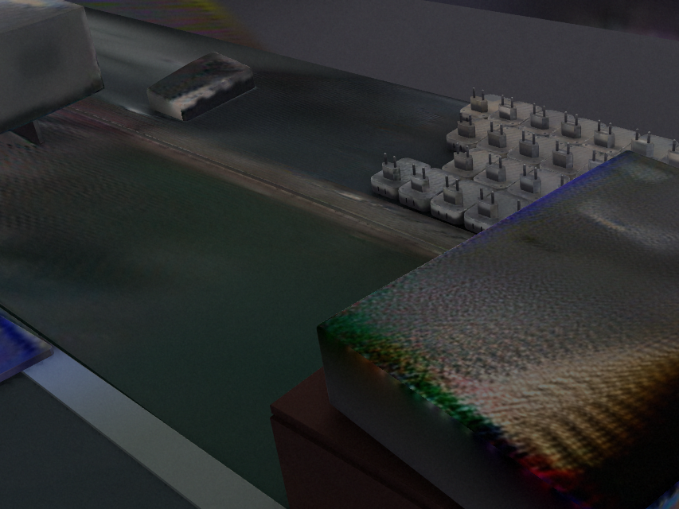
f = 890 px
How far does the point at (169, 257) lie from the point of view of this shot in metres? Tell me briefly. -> Close to 1.27 m.
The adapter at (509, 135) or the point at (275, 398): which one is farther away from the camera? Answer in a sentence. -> My answer is the adapter at (509, 135).
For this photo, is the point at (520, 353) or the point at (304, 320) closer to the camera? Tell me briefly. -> The point at (520, 353), by the look of it.
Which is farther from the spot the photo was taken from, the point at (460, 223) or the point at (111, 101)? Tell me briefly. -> the point at (111, 101)
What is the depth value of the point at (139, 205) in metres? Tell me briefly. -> Roughly 1.41 m from the viewpoint.
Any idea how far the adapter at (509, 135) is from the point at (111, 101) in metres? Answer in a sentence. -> I get 0.83 m.
